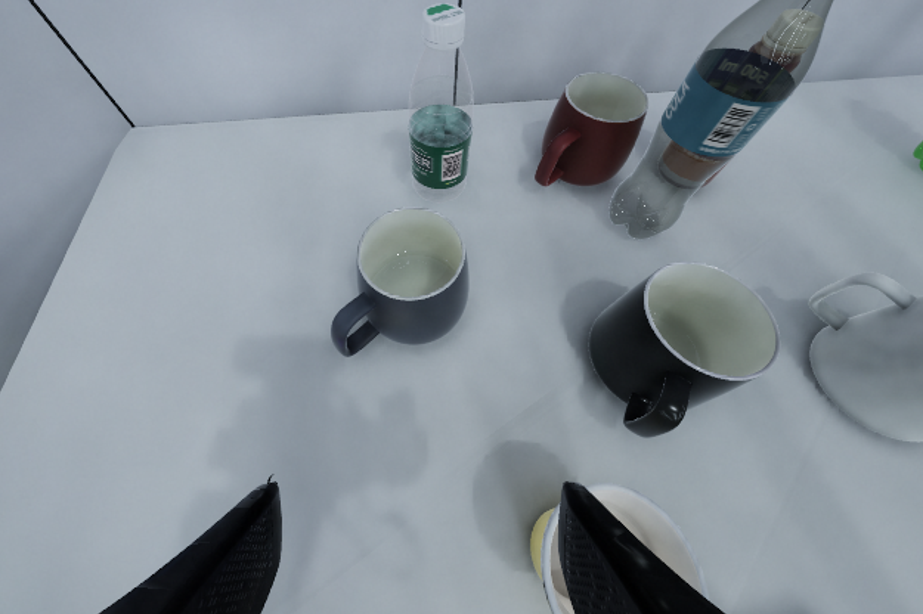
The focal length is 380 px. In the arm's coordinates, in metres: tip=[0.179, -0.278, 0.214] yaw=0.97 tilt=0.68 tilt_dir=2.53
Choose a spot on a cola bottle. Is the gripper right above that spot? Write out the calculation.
Cola bottle: at (711, 93)
Where the gripper would land: (426, 499)
Error right in the image ≈ 0.190 m
Error up in the image ≈ 0.229 m
Image right, in the arm's axes = (cos(yaw), sin(yaw)) = (cos(0.97), sin(0.97)) = (0.565, 0.825)
Image up, in the arm's axes = (-sin(yaw), cos(yaw)) = (-0.825, 0.565)
Move = error right * image right + error up * image up = 0.190 * (0.565, 0.825) + 0.229 * (-0.825, 0.565) = (-0.082, 0.286) m
New position = tip + move = (0.179, -0.278) + (-0.082, 0.286) = (0.097, 0.008) m
Distance to move = sqrt((-0.082)^2 + 0.286^2) = 0.298 m
Lined up (within 0.02 m)? 0.298 >= 0.02, so no
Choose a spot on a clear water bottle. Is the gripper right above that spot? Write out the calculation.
Clear water bottle: at (448, 73)
Where the gripper would land: (426, 499)
Error right in the image ≈ 0.016 m
Error up in the image ≈ 0.277 m
Image right, in the arm's axes = (cos(yaw), sin(yaw)) = (cos(0.97), sin(0.97)) = (0.565, 0.825)
Image up, in the arm's axes = (-sin(yaw), cos(yaw)) = (-0.825, 0.565)
Move = error right * image right + error up * image up = 0.016 * (0.565, 0.825) + 0.277 * (-0.825, 0.565) = (-0.219, 0.170) m
New position = tip + move = (0.179, -0.278) + (-0.219, 0.170) = (-0.040, -0.108) m
Distance to move = sqrt((-0.219)^2 + 0.170^2) = 0.277 m
Lined up (within 0.02 m)? 0.277 >= 0.02, so no
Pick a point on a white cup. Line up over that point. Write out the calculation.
White cup: at (900, 366)
Where the gripper would land: (426, 499)
Error right in the image ≈ 0.321 m
Error up in the image ≈ 0.075 m
Image right, in the arm's axes = (cos(yaw), sin(yaw)) = (cos(0.97), sin(0.97)) = (0.565, 0.825)
Image up, in the arm's axes = (-sin(yaw), cos(yaw)) = (-0.825, 0.565)
Move = error right * image right + error up * image up = 0.321 * (0.565, 0.825) + 0.075 * (-0.825, 0.565) = (0.119, 0.307) m
New position = tip + move = (0.179, -0.278) + (0.119, 0.307) = (0.298, 0.029) m
Distance to move = sqrt(0.119^2 + 0.307^2) = 0.329 m
Lined up to begin with (within 0.02 m)? 0.329 >= 0.02, so no
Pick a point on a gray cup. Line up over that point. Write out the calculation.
Gray cup: at (418, 259)
Where the gripper would land: (426, 499)
Error right in the image ≈ -0.008 m
Error up in the image ≈ 0.186 m
Image right, in the arm's axes = (cos(yaw), sin(yaw)) = (cos(0.97), sin(0.97)) = (0.565, 0.825)
Image up, in the arm's axes = (-sin(yaw), cos(yaw)) = (-0.825, 0.565)
Move = error right * image right + error up * image up = -0.008 * (0.565, 0.825) + 0.186 * (-0.825, 0.565) = (-0.158, 0.098) m
New position = tip + move = (0.179, -0.278) + (-0.158, 0.098) = (0.021, -0.180) m
Distance to move = sqrt((-0.158)^2 + 0.098^2) = 0.186 m
Lined up to begin with (within 0.02 m)? 0.186 >= 0.02, so no
